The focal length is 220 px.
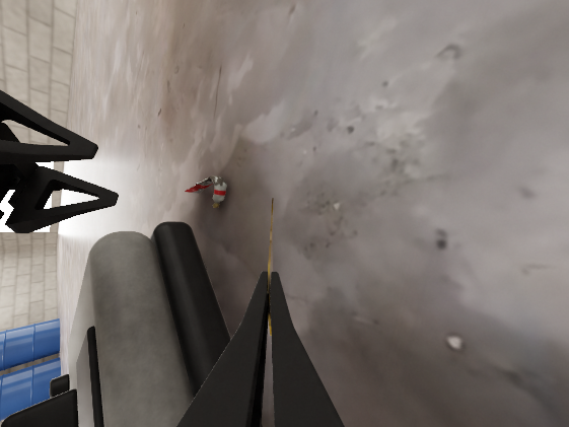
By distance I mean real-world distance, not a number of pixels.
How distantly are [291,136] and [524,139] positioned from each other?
228mm

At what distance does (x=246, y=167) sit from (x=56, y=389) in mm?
623

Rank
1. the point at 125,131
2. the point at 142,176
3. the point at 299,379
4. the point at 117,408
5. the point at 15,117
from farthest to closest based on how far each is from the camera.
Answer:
the point at 125,131 → the point at 142,176 → the point at 117,408 → the point at 15,117 → the point at 299,379

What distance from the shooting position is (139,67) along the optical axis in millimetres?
804

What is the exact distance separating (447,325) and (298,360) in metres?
0.192

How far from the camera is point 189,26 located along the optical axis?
53.8 cm

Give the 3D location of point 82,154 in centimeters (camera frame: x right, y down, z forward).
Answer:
(-15.3, -4.4, 15.9)

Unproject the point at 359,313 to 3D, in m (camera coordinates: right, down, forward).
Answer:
(0.082, 0.111, 0.239)

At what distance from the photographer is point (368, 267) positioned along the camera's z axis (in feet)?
0.771

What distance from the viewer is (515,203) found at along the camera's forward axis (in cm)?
16.8

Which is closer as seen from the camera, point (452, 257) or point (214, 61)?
point (452, 257)

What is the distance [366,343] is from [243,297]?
20.9 centimetres

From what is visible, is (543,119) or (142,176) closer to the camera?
(543,119)

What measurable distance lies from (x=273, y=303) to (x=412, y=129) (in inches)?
8.43

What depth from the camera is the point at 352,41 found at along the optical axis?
0.257m

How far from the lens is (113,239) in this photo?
31.2 cm

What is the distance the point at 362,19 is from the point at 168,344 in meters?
0.450

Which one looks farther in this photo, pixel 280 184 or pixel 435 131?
pixel 280 184

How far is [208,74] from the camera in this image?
470 millimetres

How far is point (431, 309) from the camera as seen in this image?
0.198 m

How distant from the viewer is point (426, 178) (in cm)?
20.5

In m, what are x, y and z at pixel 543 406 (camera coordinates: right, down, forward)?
(0.180, 0.135, 0.154)

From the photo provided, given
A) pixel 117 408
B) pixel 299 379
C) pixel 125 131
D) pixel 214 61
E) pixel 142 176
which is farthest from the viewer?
pixel 125 131
